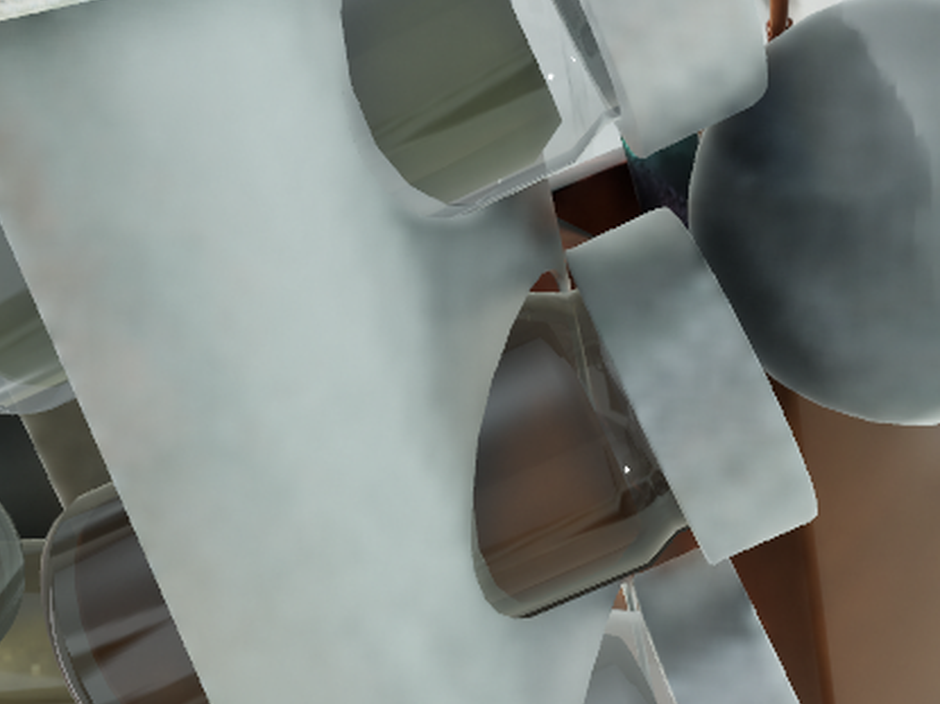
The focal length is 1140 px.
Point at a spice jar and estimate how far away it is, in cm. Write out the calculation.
Pixel: (644, 372)
Edges: (473, 484), (753, 355)
Size in the image = sqrt((753 - 473)**2 + (484 - 355)**2) = 308 px
True size ~ 3.7 cm
Depth = focal length * true size / size in the image = 1140 * 3.7 / 308 = 13.7 cm
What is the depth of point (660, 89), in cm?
11.7
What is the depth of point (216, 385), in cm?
11.1
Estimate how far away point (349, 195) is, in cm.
11.8
